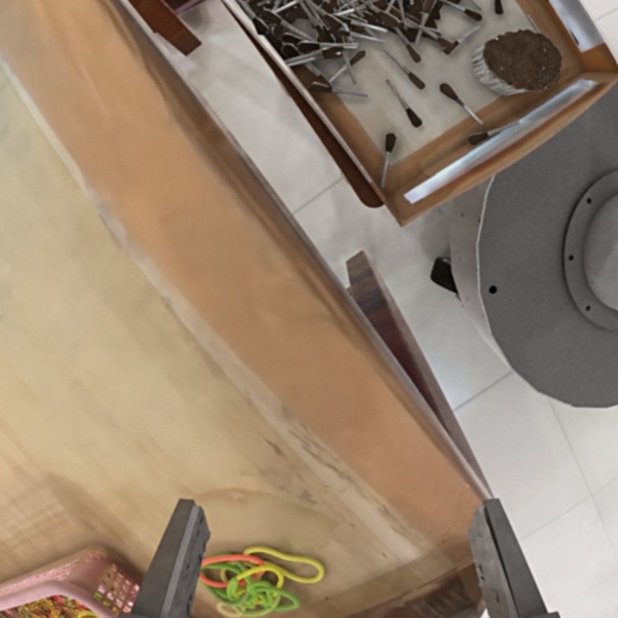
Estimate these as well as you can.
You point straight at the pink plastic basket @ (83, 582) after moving 6 inches left and 4 inches down.
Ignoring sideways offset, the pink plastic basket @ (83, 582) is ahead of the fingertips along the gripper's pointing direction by 1 inch.
